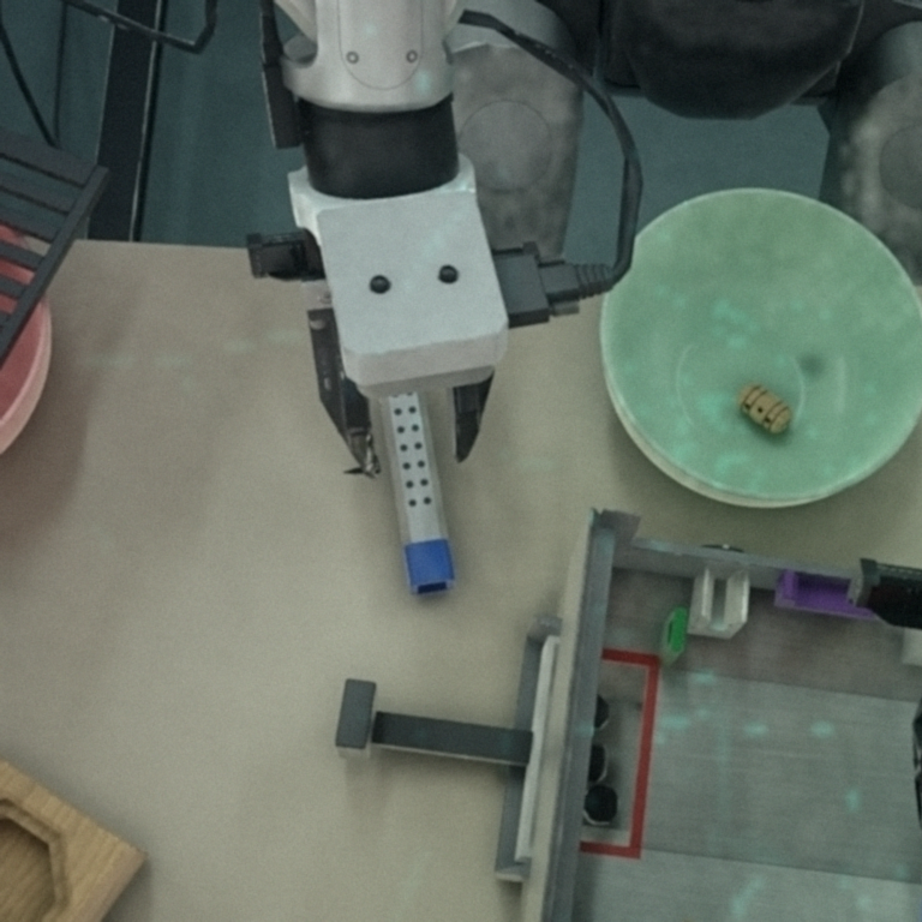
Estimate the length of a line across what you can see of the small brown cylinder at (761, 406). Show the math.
True span ≈ 2.4 cm
Edges: (740, 390), (787, 425)
Span in the image = √((787 - 740)² + (425 - 390)²) = 59 px
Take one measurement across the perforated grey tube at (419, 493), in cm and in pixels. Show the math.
True span ≈ 1.7 cm
Edges: (395, 497), (440, 490)
Span in the image = √((440 - 395)² + (497 - 490)²) = 46 px
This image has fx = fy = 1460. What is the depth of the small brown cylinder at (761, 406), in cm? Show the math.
Depth = focal length × true span / span in the image = 1460 × 2.4 / 59 = 59.4 cm
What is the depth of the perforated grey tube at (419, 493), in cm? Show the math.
Depth = focal length × true span / span in the image = 1460 × 1.7 / 46 = 54.0 cm
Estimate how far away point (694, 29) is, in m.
0.74
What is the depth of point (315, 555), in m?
0.57
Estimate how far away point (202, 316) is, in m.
0.59
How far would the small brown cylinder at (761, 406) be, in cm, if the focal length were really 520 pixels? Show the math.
Depth = focal length × true span / span in the image = 520 × 2.4 / 59 = 21.2 cm
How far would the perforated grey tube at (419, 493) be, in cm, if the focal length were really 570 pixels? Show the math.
Depth = focal length × true span / span in the image = 570 × 1.7 / 46 = 21.1 cm
